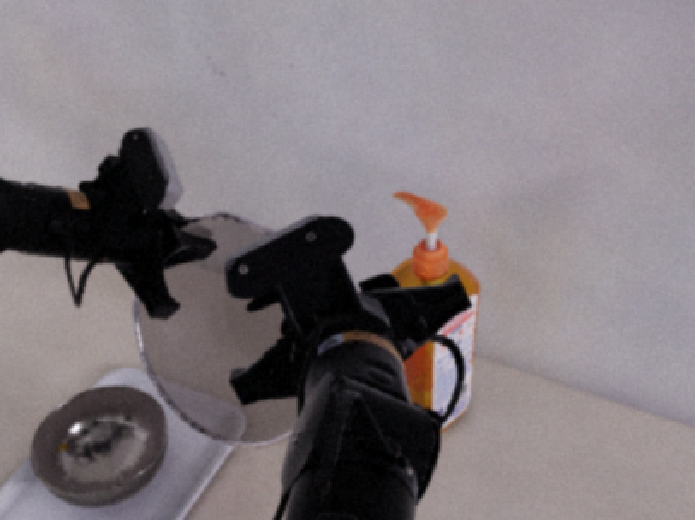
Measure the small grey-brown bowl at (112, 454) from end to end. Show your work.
Physical size: about 14.0 cm
Endpoints: (31, 446), (167, 446)
Size in the image = 167 - 31 = 136 px
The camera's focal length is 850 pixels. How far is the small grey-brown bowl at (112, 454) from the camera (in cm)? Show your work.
Depth = focal length * physical size / size in the image = 850 * 14.0 / 136 = 87.5 cm
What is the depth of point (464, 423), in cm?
95.5
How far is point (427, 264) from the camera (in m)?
0.802
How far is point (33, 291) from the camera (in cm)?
113.2
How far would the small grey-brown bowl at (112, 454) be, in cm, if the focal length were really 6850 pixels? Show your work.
Depth = focal length * physical size / size in the image = 6850 * 14.0 / 136 = 705.1 cm
